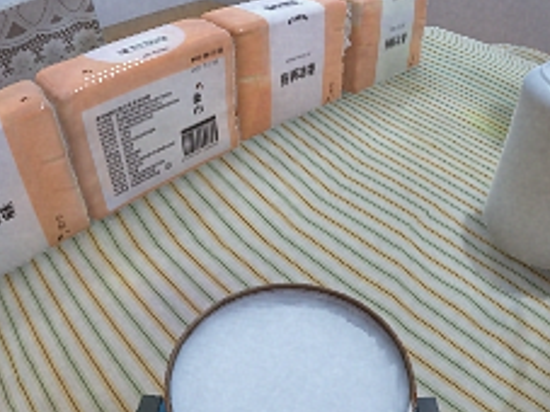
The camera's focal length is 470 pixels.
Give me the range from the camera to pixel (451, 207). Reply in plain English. The depth of pixel (451, 207) is 0.272 m.
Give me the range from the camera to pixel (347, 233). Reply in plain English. The depth of pixel (347, 233) is 0.256 m.
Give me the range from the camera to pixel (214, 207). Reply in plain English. The depth of pixel (214, 207) is 0.276 m.
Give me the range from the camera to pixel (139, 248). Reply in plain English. The depth of pixel (139, 248) is 0.250 m.
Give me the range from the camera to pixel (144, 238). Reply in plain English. The depth of pixel (144, 238) is 0.256 m.
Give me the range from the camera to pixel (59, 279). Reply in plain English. The depth of pixel (59, 279) is 0.232 m.
